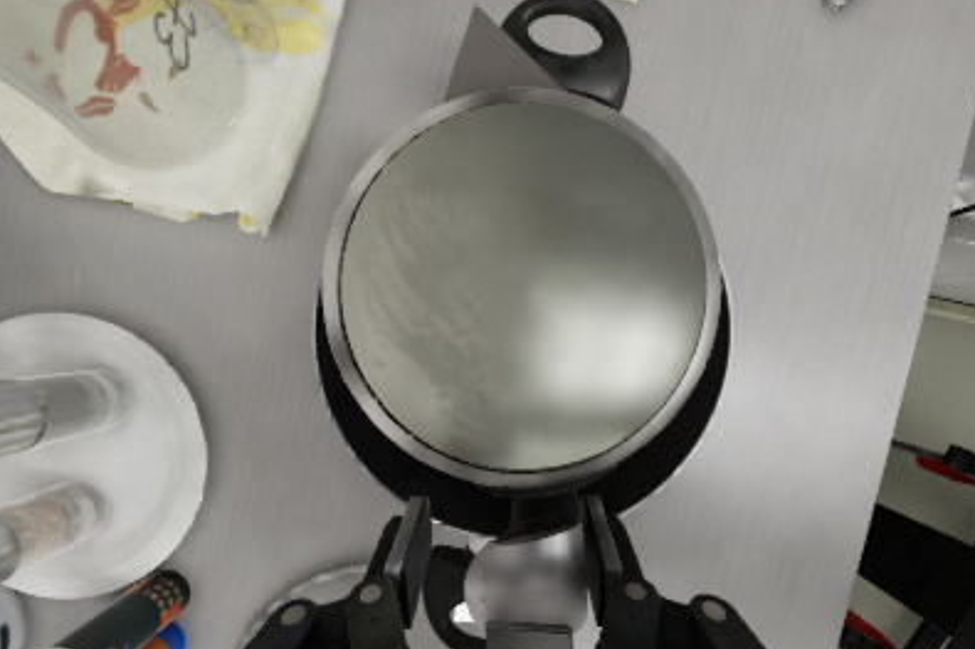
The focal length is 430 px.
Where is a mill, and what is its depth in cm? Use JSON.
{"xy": [53, 526], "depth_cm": 30.9}
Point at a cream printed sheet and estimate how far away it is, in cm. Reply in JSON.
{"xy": [275, 136], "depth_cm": 33.7}
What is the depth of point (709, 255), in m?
0.12
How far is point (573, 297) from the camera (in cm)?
11.2
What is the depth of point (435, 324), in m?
0.11
